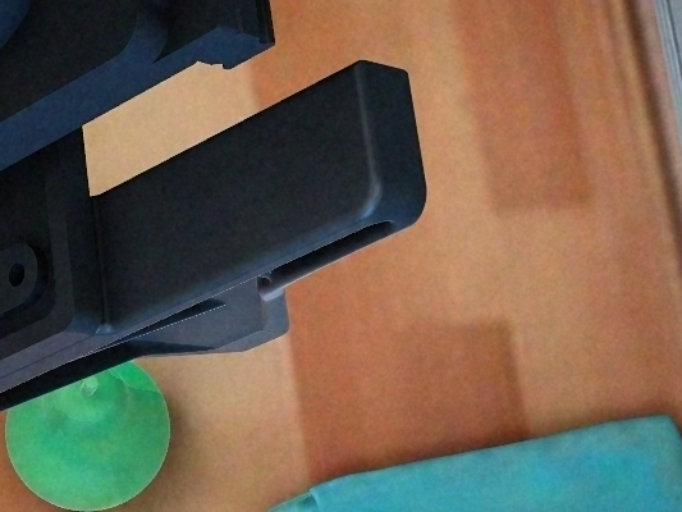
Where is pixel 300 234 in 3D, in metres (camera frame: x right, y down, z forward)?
(-0.005, -0.003, 0.285)

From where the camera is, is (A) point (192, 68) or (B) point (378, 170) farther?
(A) point (192, 68)

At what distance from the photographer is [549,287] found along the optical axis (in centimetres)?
60.6

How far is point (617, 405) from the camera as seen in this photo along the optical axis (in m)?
0.596

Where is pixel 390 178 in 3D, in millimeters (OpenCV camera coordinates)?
(6, -10, 279)

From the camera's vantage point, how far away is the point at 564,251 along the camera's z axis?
610mm

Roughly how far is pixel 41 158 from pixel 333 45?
316 mm

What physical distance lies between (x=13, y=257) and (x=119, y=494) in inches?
9.84

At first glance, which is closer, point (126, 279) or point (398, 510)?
point (126, 279)

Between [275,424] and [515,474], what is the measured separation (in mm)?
64

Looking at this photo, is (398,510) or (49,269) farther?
(398,510)

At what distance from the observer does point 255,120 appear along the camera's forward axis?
294mm

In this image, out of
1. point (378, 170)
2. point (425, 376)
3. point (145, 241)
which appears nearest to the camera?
point (378, 170)

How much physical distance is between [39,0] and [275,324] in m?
0.105

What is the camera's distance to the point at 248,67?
0.622m

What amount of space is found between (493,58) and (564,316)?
3.08 inches

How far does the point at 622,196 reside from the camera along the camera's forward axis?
0.617 meters

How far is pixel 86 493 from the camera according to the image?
1.812 ft

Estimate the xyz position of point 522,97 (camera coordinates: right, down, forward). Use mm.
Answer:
(51, -44, 625)

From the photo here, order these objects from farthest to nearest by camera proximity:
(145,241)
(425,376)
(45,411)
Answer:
(425,376), (45,411), (145,241)

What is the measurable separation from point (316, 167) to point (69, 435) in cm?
26.6

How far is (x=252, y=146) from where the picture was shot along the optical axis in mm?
293

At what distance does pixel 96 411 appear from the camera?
1.750ft
